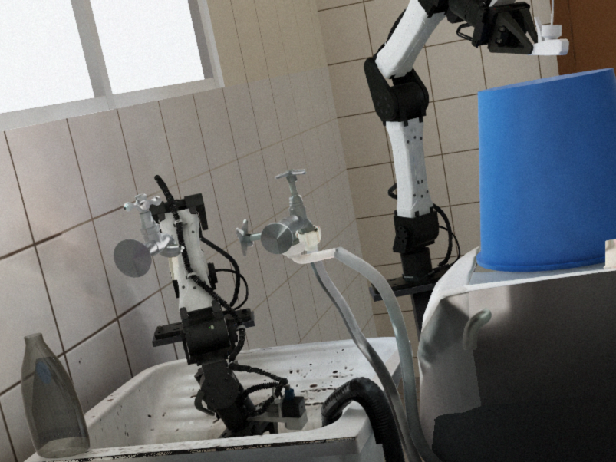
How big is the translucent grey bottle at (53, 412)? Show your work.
Actual size ≈ 18.9 cm
Opposite edges: (32, 333), (65, 457)
Apparent size = √((65 - 32)² + (457 - 333)²) = 128 px
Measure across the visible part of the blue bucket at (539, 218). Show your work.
Actual size ≈ 28.1 cm
Opposite edges: (538, 79), (571, 267)
Apparent size = √((571 - 538)² + (267 - 79)²) = 191 px
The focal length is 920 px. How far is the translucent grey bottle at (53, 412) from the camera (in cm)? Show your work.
Distance from the camera = focal length × actual size / apparent size = 920 × 18.9 / 128 = 135.8 cm
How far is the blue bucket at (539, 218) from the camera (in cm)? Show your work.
Distance from the camera = focal length × actual size / apparent size = 920 × 28.1 / 191 = 135.4 cm
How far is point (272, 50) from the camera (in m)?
2.967
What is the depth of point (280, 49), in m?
3.042
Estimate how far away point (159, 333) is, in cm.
187.2
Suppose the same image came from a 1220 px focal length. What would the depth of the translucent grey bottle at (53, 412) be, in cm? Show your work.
Distance from the camera = focal length × actual size / apparent size = 1220 × 18.9 / 128 = 180.1 cm
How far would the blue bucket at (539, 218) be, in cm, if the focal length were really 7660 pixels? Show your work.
Distance from the camera = focal length × actual size / apparent size = 7660 × 28.1 / 191 = 1126.9 cm
